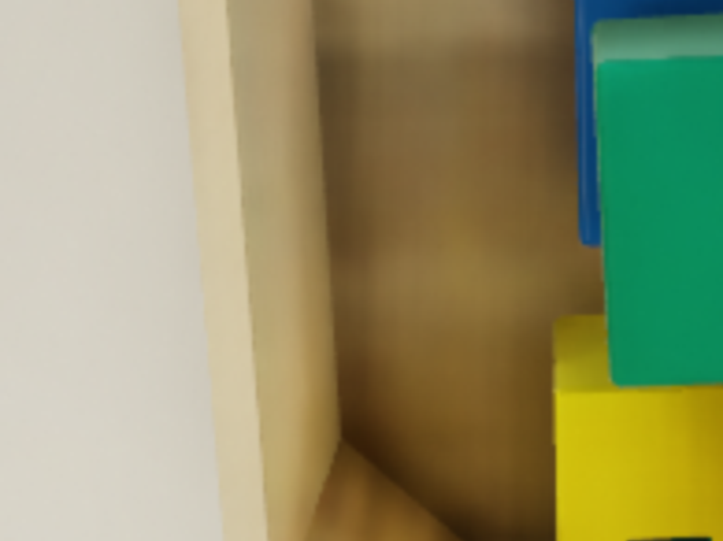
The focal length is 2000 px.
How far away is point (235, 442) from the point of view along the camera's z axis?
189 millimetres

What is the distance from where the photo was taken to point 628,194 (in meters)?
0.177

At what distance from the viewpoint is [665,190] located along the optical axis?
17.7cm

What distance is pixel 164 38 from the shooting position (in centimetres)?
24.3

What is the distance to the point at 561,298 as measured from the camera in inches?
9.47

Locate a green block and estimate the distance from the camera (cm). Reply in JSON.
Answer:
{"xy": [702, 216], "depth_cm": 17.7}

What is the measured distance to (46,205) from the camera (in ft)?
0.818

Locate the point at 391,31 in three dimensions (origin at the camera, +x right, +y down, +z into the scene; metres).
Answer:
(0.004, -0.028, 0.235)

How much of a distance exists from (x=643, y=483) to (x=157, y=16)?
8.1cm

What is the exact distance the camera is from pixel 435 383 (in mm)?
245

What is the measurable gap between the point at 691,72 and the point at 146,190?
0.301ft

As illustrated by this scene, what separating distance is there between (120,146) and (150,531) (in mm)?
50

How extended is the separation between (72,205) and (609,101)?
3.66 inches

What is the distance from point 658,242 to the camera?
0.178 metres

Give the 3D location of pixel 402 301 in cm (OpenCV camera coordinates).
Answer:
(0.5, 0.4, 24.3)
